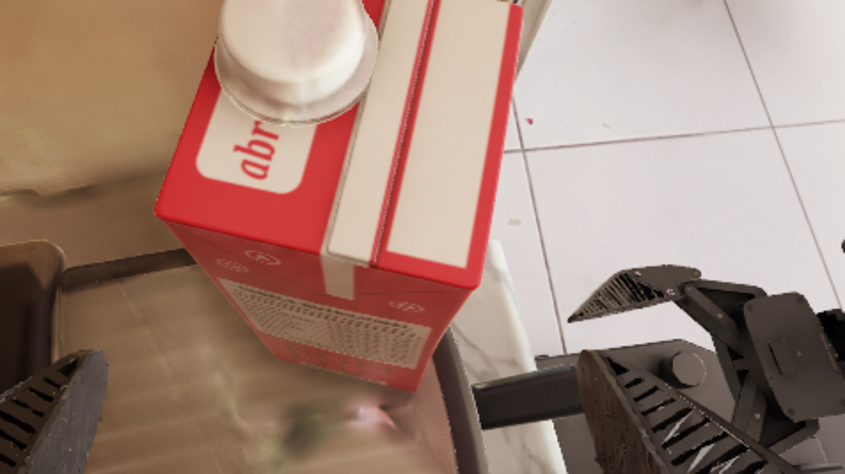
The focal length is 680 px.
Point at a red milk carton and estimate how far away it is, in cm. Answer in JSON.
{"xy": [364, 252], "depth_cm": 13.3}
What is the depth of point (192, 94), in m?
0.33
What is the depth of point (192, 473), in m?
0.30
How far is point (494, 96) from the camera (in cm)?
14.9
